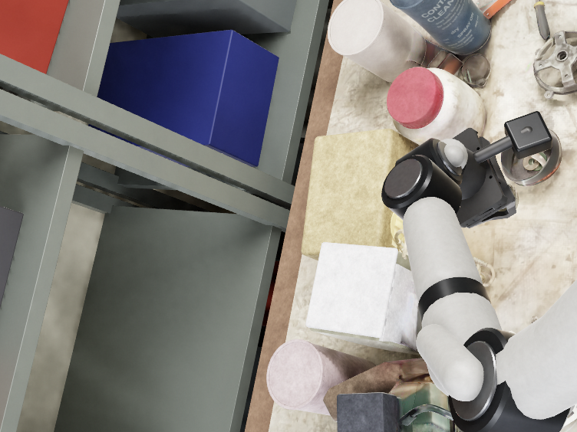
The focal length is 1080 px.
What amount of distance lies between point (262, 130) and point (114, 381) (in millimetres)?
495

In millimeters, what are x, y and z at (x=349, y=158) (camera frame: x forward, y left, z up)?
(1466, -83, 77)

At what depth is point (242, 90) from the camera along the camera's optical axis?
171.9cm

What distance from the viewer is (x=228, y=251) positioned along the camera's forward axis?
175.1 centimetres

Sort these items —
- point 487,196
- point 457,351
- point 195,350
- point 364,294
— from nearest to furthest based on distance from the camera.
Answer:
point 457,351
point 487,196
point 364,294
point 195,350

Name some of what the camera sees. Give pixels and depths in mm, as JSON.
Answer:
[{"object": "beige tub", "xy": [379, 40], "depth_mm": 1492}]

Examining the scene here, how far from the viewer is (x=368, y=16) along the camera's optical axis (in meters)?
1.503

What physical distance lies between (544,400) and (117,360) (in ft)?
3.789

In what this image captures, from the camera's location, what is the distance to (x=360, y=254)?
1.335 metres

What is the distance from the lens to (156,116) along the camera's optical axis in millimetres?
1756

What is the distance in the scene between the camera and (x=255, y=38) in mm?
1838

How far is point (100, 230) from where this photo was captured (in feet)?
6.506

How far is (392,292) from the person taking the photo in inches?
51.20

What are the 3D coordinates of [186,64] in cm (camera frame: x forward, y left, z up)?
(174.5, 16.5, 24.4)

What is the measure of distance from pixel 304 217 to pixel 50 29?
466 mm

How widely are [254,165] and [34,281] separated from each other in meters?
0.498

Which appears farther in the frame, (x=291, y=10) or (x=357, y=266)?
(x=291, y=10)

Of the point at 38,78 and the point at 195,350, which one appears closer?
the point at 38,78
